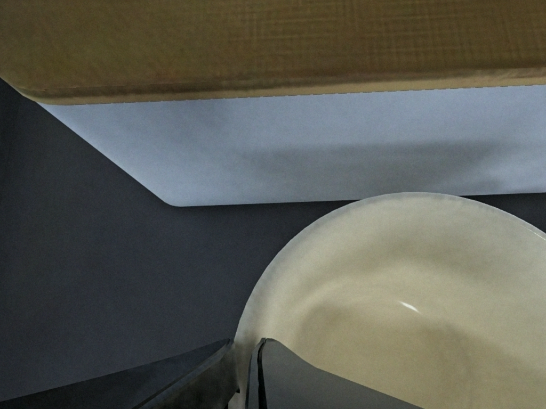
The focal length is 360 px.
How far is the surface at (54, 185) located from the surface at (361, 92)? Roughly is fine.
6 inches
Camera distance of the surface at (54, 185)? Roughly is fine.
6 inches
From this vantage point, how far off is the surface at (14, 317)? Roughly is fine.
6 inches
Tell me how far it is between the surface at (321, 31) and the surface at (191, 56). Roughly is fine.
1 inch
Estimate the distance between the camera and the surface at (460, 40). Roughly is fine.
3 inches
how far away is the surface at (460, 40) from the surface at (14, 317)
Roughly is fine.
7 inches
What's the z-distance of the surface at (493, 230) from the camera? Roughly is fine.
4 inches
How far is the surface at (361, 92) from me, looking through this camera? Roughly is fine.
3 inches
